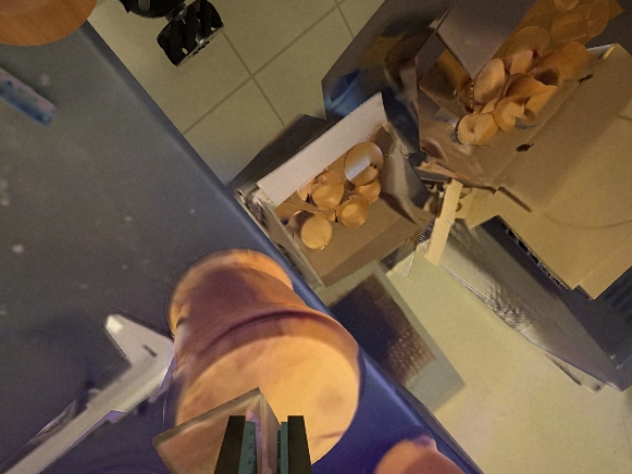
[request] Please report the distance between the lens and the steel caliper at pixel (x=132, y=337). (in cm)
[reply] 20.7 centimeters.
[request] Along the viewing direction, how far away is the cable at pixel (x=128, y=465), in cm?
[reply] 22.8 centimeters.
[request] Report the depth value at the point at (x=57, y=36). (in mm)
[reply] 157 millimeters.
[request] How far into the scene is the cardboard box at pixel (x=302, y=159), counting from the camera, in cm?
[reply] 67.7 centimeters.
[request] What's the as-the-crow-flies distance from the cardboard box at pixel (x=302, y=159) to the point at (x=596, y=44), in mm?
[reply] 1047 millimeters.
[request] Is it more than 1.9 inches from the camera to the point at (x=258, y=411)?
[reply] Yes.
